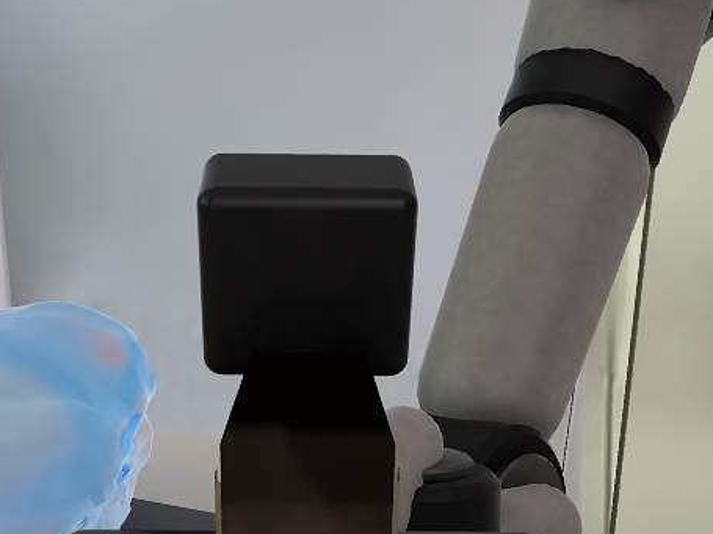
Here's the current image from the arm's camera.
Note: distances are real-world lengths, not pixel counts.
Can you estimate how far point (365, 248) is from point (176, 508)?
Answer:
84.6 cm
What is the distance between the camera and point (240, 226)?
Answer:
20.5 cm
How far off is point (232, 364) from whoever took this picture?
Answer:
21.9 cm
